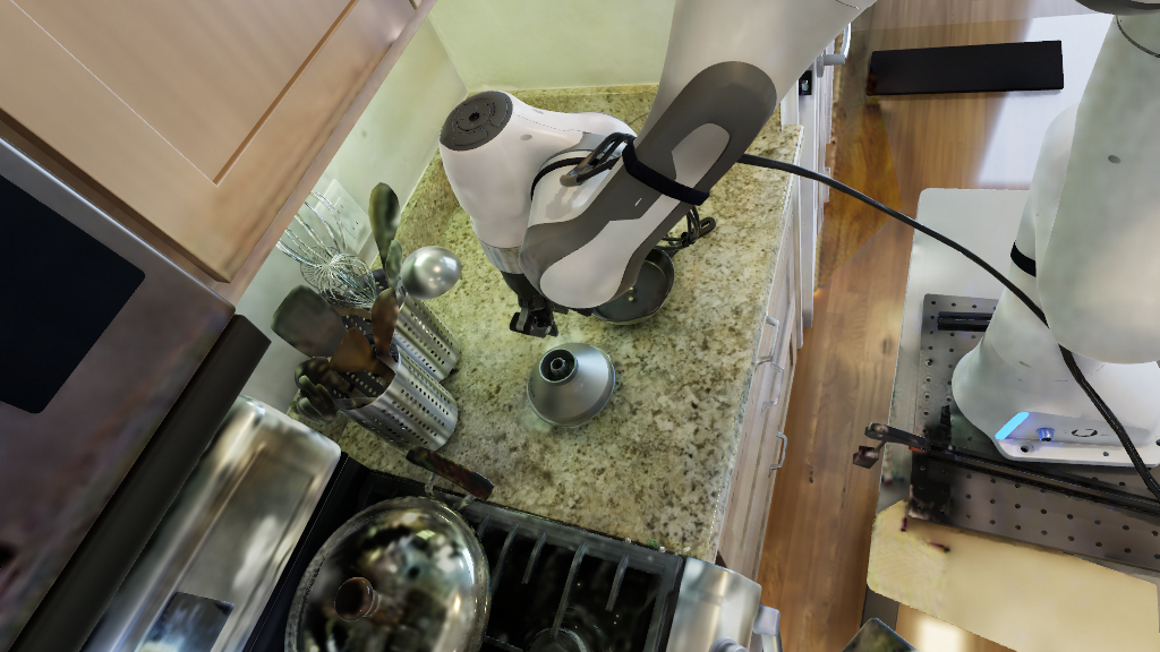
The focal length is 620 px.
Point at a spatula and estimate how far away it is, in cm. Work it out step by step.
Pixel: (300, 325)
Endpoints: (293, 347), (327, 302)
Span in the image = √((327 - 293)² + (347 - 302)²) = 56 px
True span ≈ 7.3 cm
Depth = focal length · true span / span in the image = 620 · 7.3 / 56 = 80.8 cm
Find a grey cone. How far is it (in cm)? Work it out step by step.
Pixel: (574, 367)
Endpoints: (527, 384), (615, 384)
Span in the image = 615 - 527 = 88 px
True span ≈ 13.2 cm
Depth = focal length · true span / span in the image = 620 · 13.2 / 88 = 93.0 cm
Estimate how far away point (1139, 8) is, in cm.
28.0
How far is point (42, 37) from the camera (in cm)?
37.4
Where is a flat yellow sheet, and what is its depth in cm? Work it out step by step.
Pixel: (1118, 610)
Endpoints: (996, 642), (1030, 544)
Span in the image = √((1030 - 996)² + (642 - 544)²) = 104 px
True span ≈ 12.1 cm
Depth = focal length · true span / span in the image = 620 · 12.1 / 104 = 72.1 cm
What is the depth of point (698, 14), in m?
0.370
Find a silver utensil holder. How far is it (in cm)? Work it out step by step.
Pixel: (445, 417)
Endpoints: (368, 431), (425, 370)
Span in the image = √((425 - 368)² + (431 - 370)²) = 83 px
True span ≈ 11.6 cm
Depth = focal length · true span / span in the image = 620 · 11.6 / 83 = 86.7 cm
